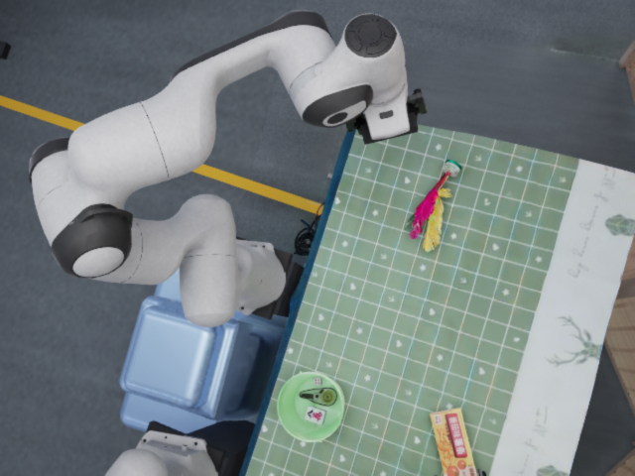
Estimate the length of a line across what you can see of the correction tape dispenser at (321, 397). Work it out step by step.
Actual span ~ 8.9 cm
Edges: (299, 397), (337, 397)
Span in pixels = 337 - 299 = 38 px
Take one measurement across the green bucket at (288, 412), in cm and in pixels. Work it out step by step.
Actual span ~ 14.9 cm
Edges: (308, 442), (312, 372)
Span in pixels = sqrt((312 - 308)**2 + (442 - 372)**2) = 70 px
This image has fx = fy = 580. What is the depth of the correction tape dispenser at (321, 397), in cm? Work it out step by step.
Distance from the camera = focal length * actual span / span in pixels = 580 * 8.9 / 38 = 135.8 cm
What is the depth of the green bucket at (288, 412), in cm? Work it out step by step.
Distance from the camera = focal length * actual span / span in pixels = 580 * 14.9 / 70 = 123.5 cm
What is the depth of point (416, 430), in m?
1.313
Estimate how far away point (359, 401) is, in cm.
134.8
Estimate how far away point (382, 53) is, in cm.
77.5
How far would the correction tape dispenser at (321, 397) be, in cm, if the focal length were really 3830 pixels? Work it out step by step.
Distance from the camera = focal length * actual span / span in pixels = 3830 * 8.9 / 38 = 897.0 cm
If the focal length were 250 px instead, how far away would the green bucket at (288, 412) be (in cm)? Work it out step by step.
Distance from the camera = focal length * actual span / span in pixels = 250 * 14.9 / 70 = 53.2 cm
